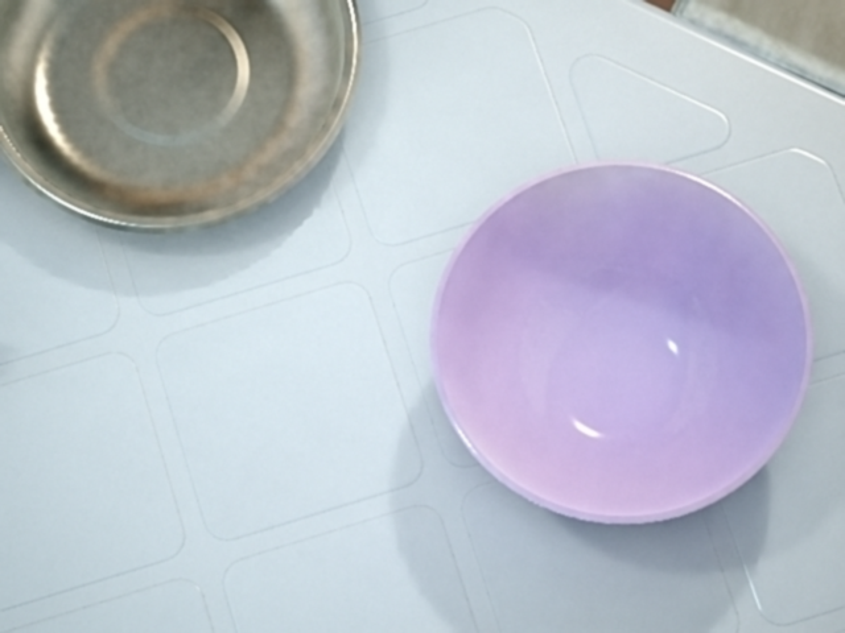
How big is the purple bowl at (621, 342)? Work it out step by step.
Real size ≈ 15.2 cm
Edge pixels: (429, 341), (812, 341)
Size in the image = 812 − 429 = 383 px
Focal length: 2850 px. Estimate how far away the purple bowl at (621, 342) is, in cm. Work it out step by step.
Depth = focal length × real size / size in the image = 2850 × 15.2 / 383 = 113.1 cm
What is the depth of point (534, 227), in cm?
117.5
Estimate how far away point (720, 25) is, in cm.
125.1
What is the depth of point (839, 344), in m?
1.201
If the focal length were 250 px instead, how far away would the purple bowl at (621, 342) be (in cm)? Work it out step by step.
Depth = focal length × real size / size in the image = 250 × 15.2 / 383 = 9.9 cm
